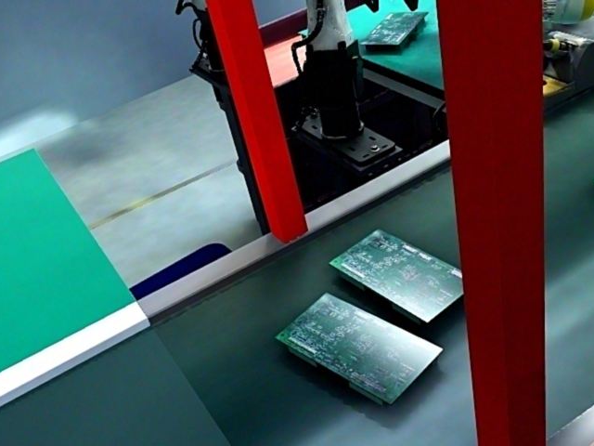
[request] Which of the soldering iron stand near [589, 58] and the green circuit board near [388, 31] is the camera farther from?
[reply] I think the green circuit board.
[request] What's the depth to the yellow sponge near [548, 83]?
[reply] Estimated at 1086 millimetres.
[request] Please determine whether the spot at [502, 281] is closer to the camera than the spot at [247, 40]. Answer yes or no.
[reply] yes
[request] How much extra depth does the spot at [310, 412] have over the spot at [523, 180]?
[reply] Around 297 millimetres, I think.
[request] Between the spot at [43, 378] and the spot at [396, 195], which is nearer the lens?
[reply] The spot at [43, 378] is closer.
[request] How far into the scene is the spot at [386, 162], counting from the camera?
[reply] Around 1065 millimetres.
